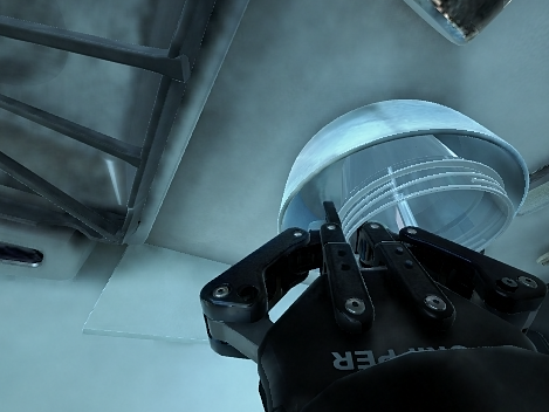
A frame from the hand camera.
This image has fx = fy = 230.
1. what is distance of the surface at (352, 139) to the camera
Reply in plain English.
The depth is 4.7 inches.
2. How much more distant from the viewpoint is the surface at (233, 226) than the surface at (172, 141)? Reply in plain English.
About 4.0 inches.
3. Report the point-to-point distance between the surface at (389, 35) and the surface at (517, 76). Reply in plain English.
Around 3.9 inches, point to point.
4. How far off is the surface at (517, 76) from whoever took this picture? Reply in plain English.
Maybe 5.3 inches.
5. quick q: the surface at (292, 71) farther from cam than the surface at (393, 118)? Reply YES or NO.
YES
